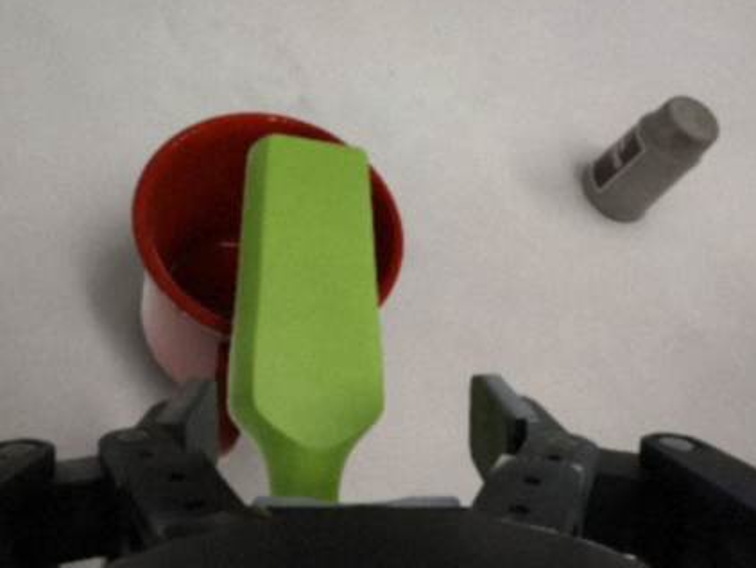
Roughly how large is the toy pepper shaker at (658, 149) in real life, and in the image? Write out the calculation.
Real size: about 7.7 cm
Endpoints: (596, 209), (704, 105)
Apparent size = sqrt((704 - 596)^2 + (209 - 105)^2) = 150 px
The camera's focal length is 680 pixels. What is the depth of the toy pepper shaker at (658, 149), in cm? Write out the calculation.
Depth = focal length * real size / apparent size = 680 * 7.7 / 150 = 34.9 cm
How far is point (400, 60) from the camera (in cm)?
41.0
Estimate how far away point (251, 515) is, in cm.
8.0
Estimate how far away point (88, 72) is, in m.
0.339
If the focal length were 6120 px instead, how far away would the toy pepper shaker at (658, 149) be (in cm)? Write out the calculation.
Depth = focal length * real size / apparent size = 6120 * 7.7 / 150 = 314.2 cm
